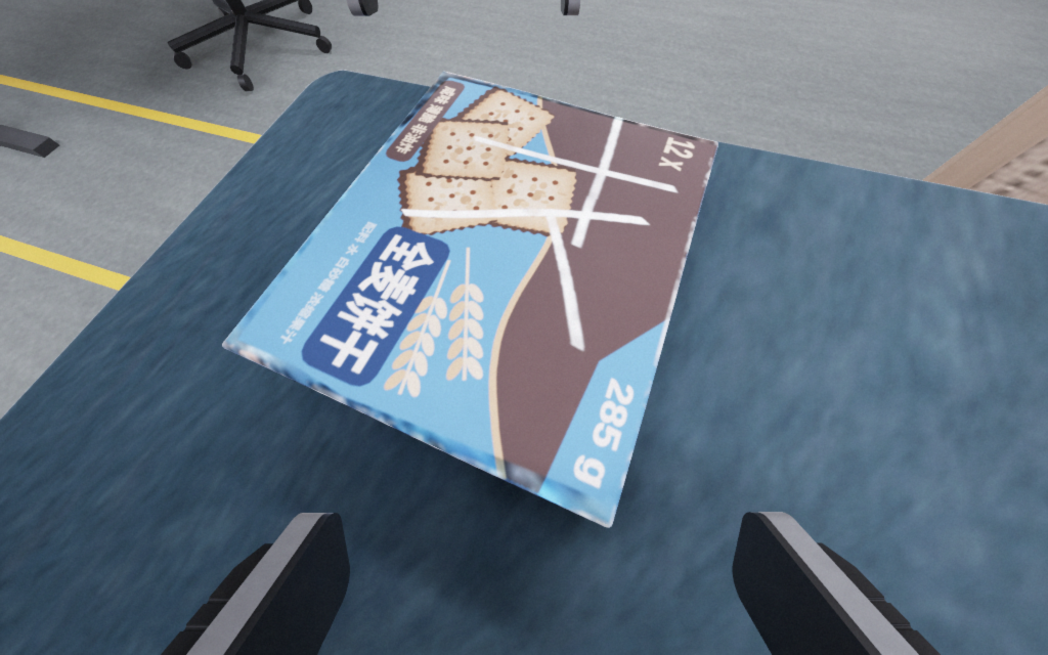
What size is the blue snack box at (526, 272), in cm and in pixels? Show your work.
Actual size ≈ 14.1 cm
Edges: (347, 189), (665, 336)
Apparent size = √((665 - 347)² + (336 - 189)²) = 350 px
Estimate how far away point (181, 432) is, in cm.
15.9
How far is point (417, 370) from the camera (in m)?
0.116
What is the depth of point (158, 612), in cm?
13.1
